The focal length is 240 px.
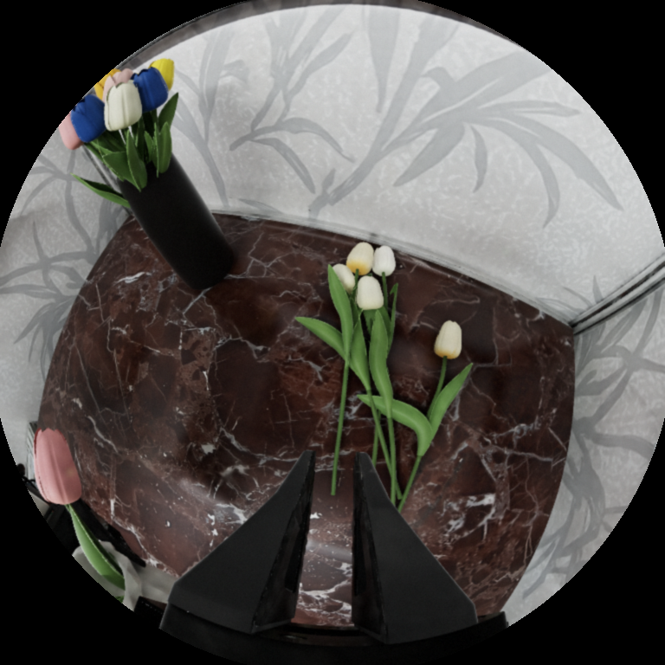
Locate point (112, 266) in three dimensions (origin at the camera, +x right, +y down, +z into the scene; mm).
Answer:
(-505, -152, 362)

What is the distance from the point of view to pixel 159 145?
12.5 centimetres

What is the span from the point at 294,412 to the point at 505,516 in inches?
13.76

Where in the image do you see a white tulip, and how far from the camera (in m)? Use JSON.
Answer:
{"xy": [386, 263], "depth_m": 0.307}

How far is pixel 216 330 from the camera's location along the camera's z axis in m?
0.30

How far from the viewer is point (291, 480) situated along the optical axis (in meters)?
0.07

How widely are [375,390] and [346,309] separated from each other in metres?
0.10

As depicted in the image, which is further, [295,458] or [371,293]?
[371,293]

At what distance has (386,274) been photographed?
0.32 meters

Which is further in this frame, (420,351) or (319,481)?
(420,351)

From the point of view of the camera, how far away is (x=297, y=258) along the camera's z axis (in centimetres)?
34.5

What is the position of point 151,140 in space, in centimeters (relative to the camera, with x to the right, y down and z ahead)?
(-17.3, -18.3, 12.3)

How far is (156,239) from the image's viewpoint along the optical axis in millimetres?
214

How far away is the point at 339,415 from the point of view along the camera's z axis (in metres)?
0.26

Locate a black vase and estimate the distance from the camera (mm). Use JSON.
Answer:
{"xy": [206, 264], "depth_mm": 285}

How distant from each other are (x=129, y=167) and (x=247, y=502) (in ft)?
1.23

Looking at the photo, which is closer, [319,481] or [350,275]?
[319,481]

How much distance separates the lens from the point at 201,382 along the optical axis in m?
0.28

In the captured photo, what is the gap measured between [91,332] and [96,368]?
90 millimetres
